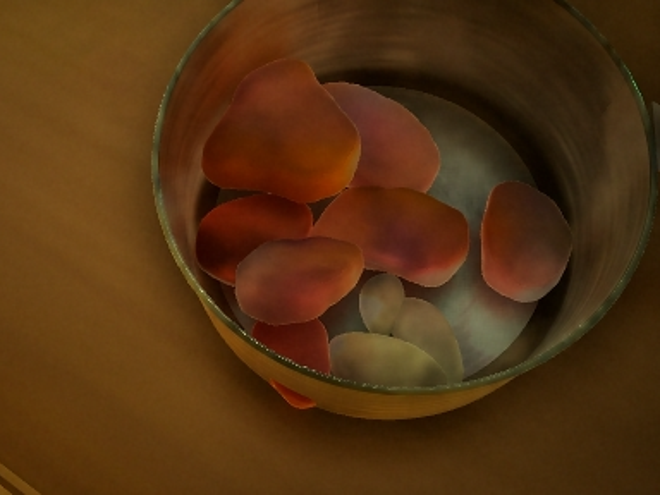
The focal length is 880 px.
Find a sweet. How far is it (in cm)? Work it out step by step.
Position in the image: (538, 229)
Edge pixels: (526, 184), (526, 302)
Size in pixels = 302 - 184 = 118 px
True size ~ 2.0 cm
Depth = focal length * true size / size in pixels = 880 * 2.0 / 118 = 14.9 cm
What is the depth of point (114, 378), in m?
0.153
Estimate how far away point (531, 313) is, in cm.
15.0
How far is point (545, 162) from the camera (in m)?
0.158
